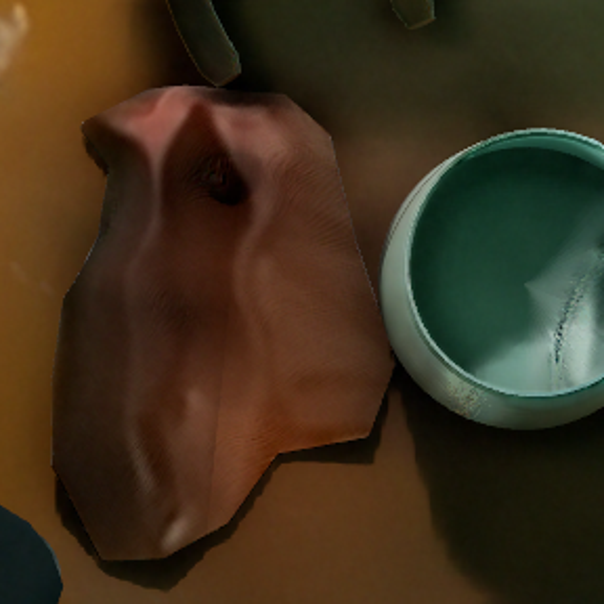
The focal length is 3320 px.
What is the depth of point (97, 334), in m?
0.705
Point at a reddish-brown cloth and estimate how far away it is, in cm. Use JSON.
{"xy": [206, 307], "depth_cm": 70.6}
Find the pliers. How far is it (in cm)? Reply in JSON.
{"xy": [212, 38], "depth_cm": 70.9}
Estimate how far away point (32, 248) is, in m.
0.715
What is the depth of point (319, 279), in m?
0.707
